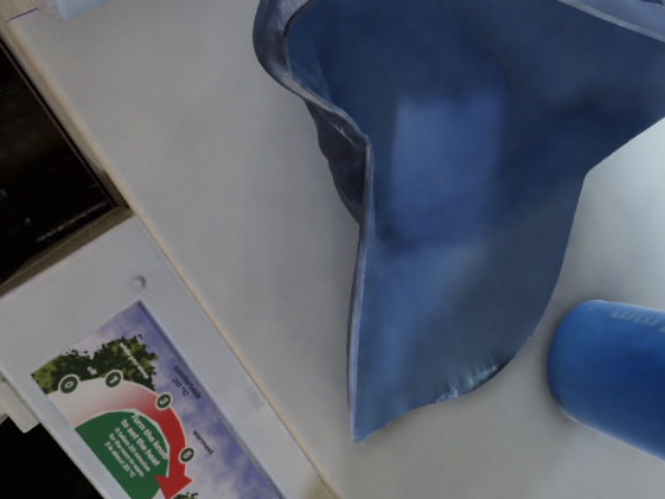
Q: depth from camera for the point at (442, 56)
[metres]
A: 0.297 metres.
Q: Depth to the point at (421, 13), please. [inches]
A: 11.5 inches.
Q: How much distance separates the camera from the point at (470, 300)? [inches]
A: 12.0 inches.
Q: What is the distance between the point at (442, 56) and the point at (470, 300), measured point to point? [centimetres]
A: 12.6 centimetres.
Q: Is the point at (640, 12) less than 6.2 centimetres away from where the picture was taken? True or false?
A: False.
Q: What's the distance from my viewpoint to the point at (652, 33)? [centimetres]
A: 15.2 centimetres.
